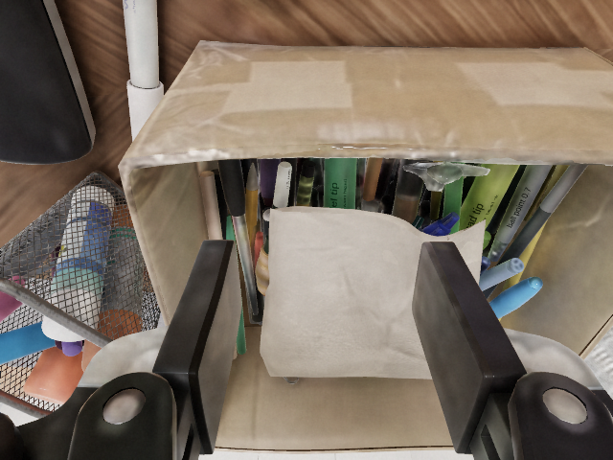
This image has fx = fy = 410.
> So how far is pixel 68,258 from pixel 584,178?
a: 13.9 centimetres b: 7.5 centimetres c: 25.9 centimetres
c
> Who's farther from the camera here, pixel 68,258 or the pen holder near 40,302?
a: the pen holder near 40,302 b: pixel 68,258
b
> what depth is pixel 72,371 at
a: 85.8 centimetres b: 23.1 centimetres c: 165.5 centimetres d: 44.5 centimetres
b
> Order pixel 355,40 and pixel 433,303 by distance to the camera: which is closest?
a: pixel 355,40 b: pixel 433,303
b
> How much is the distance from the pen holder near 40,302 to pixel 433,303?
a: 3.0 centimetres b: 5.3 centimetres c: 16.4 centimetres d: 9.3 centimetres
c
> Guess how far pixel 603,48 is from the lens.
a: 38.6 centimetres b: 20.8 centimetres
b
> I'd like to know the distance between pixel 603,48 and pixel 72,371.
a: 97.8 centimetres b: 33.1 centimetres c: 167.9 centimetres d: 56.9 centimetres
b
